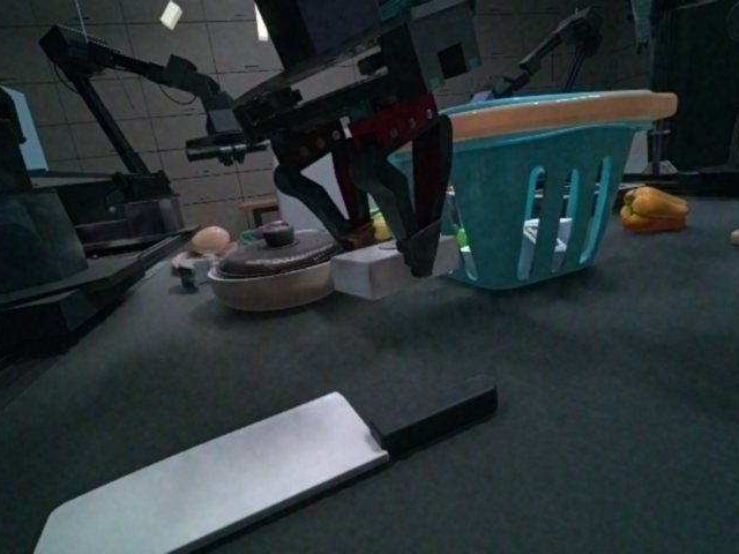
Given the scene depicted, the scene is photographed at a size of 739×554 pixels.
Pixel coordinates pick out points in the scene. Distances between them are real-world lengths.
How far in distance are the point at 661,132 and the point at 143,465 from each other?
3.433ft

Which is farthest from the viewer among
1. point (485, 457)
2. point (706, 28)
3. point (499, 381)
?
point (706, 28)

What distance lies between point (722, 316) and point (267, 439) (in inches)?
9.43

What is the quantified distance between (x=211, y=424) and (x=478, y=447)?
0.114m

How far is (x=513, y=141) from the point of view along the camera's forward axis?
0.227 m

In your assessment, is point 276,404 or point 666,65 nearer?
point 276,404

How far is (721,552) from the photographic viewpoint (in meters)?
0.092

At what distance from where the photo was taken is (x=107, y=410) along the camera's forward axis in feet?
0.672

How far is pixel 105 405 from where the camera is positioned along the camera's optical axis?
0.689ft

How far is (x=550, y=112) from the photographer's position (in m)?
0.212

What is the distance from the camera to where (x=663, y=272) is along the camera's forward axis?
0.286 metres

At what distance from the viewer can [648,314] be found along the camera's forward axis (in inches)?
8.75

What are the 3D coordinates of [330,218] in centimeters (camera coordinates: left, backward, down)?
(2.2, -23.6, -3.4)

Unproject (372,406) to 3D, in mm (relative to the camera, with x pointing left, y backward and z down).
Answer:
(-2, -174, 56)

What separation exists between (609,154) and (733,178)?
0.404 metres

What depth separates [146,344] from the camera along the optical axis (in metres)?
0.289

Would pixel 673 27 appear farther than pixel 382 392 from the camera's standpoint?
Yes
